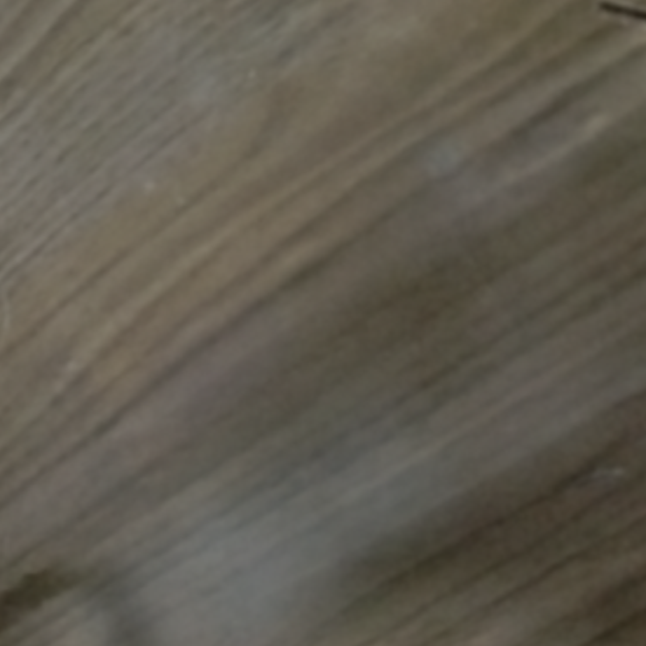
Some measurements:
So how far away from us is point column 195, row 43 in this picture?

16.1 centimeters

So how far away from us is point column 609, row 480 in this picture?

15.1 centimeters

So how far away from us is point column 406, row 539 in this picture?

15.8 centimeters

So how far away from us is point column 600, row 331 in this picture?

15.0 centimeters

